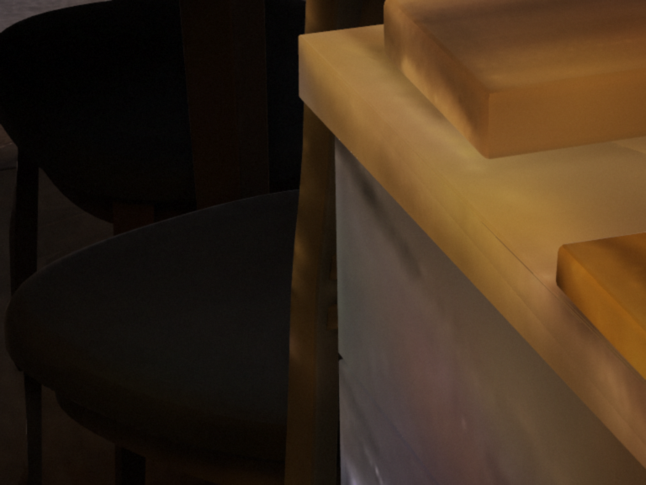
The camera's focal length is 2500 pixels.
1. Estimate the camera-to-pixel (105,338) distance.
6.8 feet.
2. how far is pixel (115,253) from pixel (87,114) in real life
1.2 feet.
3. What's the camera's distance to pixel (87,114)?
8.4 feet.
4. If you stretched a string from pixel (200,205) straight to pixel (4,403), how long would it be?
2.0 feet.
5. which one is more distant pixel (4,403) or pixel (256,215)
Pixel (4,403).
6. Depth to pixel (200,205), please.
7.9 feet.
